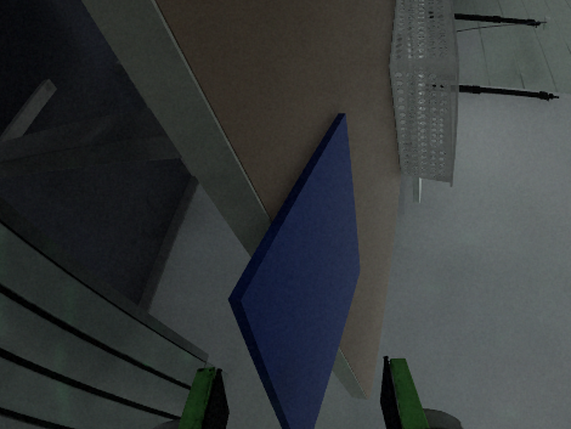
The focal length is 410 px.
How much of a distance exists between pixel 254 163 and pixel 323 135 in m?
0.077

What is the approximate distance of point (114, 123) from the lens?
1.991ft

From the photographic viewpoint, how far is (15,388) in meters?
0.170

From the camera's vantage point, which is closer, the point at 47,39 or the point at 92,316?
the point at 92,316

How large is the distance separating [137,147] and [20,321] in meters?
0.432

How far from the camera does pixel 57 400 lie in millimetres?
196

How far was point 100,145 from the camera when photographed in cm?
58.9

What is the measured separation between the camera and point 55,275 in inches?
8.04

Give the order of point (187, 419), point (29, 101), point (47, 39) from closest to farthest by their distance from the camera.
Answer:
point (187, 419), point (29, 101), point (47, 39)

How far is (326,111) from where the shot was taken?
0.635 feet

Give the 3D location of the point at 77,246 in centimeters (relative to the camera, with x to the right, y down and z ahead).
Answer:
(-60.9, 7.7, 108.1)

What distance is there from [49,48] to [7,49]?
5.46 inches

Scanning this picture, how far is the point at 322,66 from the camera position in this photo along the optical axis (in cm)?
18.5

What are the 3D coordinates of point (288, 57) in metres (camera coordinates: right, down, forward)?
(0.001, -0.058, 0.144)

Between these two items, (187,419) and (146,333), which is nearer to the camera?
(187,419)

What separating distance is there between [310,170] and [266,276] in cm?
5.6

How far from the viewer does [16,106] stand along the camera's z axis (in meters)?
0.859
